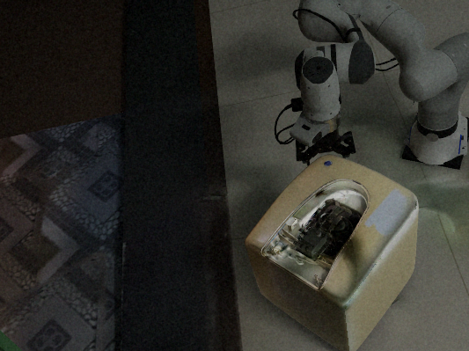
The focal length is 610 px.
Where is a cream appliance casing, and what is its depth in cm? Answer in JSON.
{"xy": [343, 270], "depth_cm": 136.3}
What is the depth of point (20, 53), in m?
2.96
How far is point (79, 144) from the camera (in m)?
2.44
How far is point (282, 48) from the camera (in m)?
2.40
